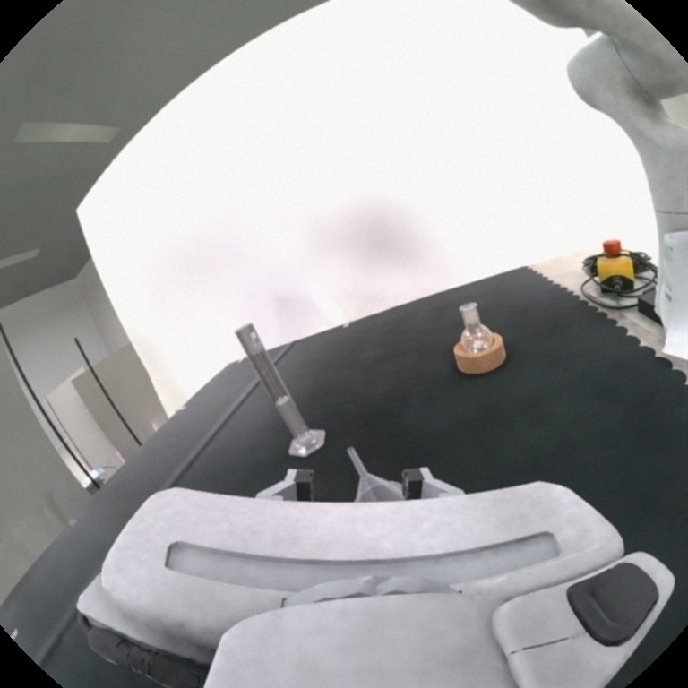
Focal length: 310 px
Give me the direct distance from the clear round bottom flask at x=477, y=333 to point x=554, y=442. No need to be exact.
21 cm

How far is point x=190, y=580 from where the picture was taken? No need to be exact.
7 cm

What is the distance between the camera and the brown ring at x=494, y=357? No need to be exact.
41 cm

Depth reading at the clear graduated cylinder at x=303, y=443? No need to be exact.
43 cm

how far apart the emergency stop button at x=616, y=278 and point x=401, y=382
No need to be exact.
44 cm

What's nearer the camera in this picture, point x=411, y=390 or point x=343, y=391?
Point x=411, y=390

